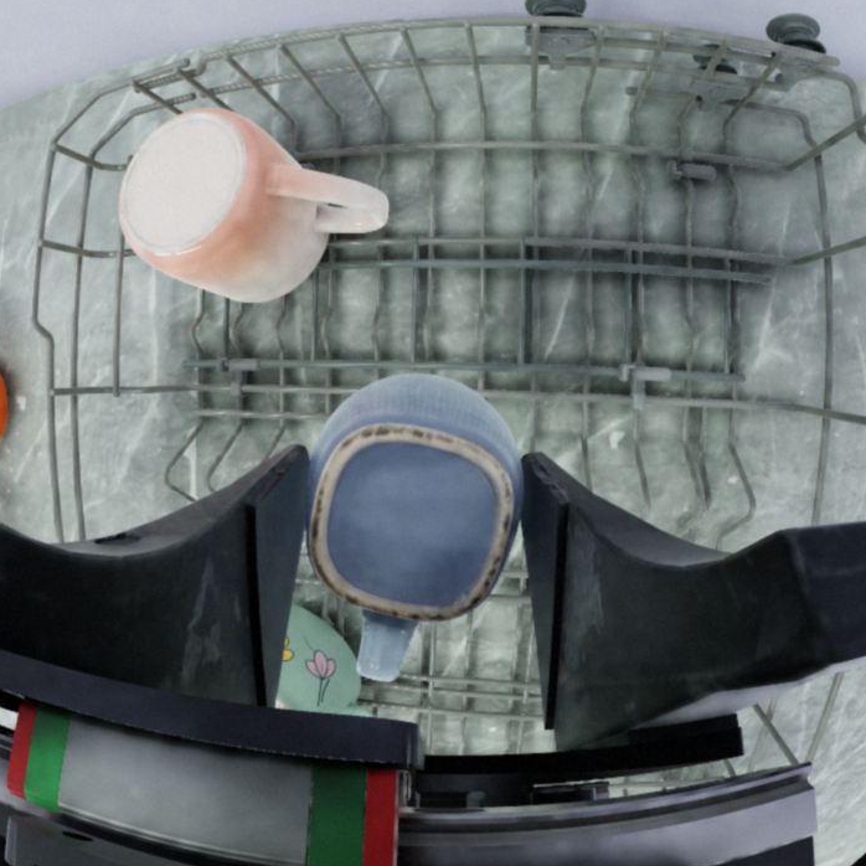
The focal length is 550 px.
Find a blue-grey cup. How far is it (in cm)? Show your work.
Location: (391, 485)
Opposite edges: (310, 563), (522, 471)
Apparent size = sqrt((522 - 310)^2 + (563 - 471)^2) = 231 px
Real size: about 5.0 cm
Distance = focal length * real size / apparent size = 550 * 5.0 / 231 = 11.9 cm
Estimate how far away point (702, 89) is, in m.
0.224
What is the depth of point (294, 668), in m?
0.278
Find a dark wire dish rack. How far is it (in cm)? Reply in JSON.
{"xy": [557, 8], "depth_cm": 19.9}
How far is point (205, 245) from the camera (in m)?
0.222
